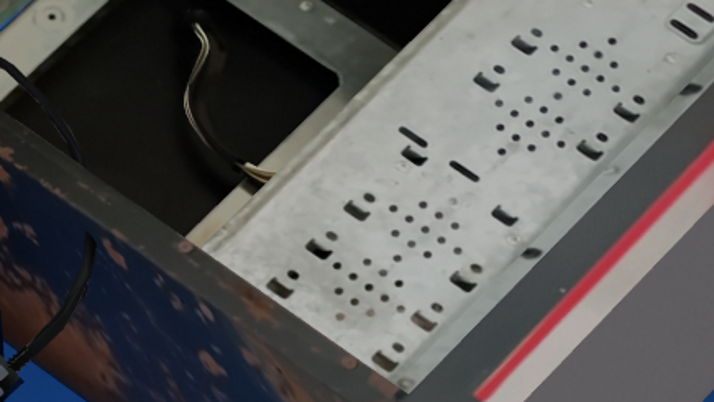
At what distance from the camera does point 499,110 appear in feet? I'd estimate 6.9 feet.
Please tell me the depth of point 509,4 as seen from the camera. Give it in feet. About 7.0 feet from the camera.
depth of point 619,155
Give it in feet. Point 619,155 sits about 6.8 feet away.
Let me know the depth of point 700,338. Give it in feet. Roughly 7.0 feet from the viewpoint.
